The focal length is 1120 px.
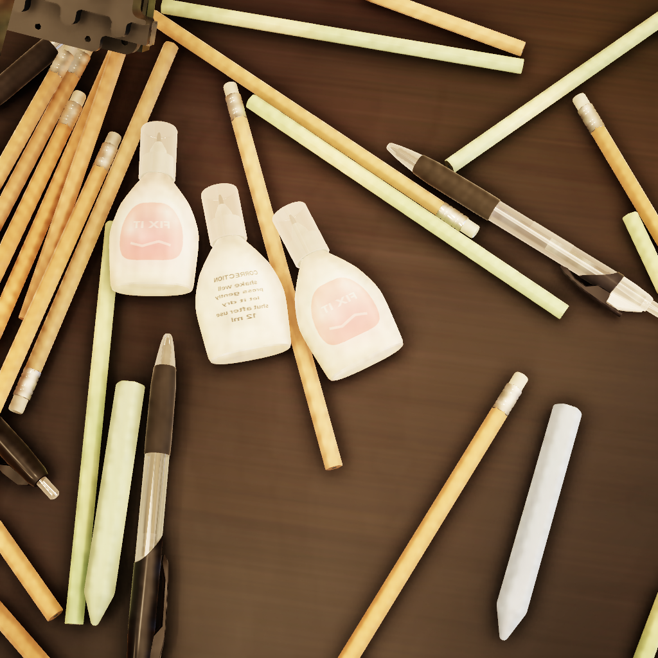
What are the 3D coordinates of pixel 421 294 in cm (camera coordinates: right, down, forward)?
(4.1, -1.5, 49.3)

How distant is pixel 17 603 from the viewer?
1.481ft

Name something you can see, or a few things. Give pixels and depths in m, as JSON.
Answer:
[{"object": "tan pencil", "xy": [57, 221], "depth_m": 0.492}, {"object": "pen", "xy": [452, 180], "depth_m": 0.497}, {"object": "white bottle", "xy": [253, 317], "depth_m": 0.468}, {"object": "pink label bottle", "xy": [342, 310], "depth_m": 0.469}]

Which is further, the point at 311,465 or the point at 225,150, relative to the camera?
the point at 225,150

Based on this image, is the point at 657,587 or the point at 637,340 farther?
the point at 637,340

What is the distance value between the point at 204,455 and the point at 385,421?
7.8 cm

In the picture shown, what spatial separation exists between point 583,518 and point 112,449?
19.6 centimetres

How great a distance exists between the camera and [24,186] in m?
0.508

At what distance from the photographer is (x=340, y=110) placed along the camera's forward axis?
0.521m

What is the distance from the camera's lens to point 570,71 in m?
0.528

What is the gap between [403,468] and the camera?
46.9cm

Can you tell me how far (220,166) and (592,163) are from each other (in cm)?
17.1

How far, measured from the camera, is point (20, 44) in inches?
20.91

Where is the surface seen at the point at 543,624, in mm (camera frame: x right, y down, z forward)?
(86, 119, 449)

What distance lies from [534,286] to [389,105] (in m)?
0.112

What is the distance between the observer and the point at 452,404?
477mm

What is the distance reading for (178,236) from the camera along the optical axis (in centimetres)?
48.0

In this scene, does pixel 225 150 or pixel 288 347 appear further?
pixel 225 150
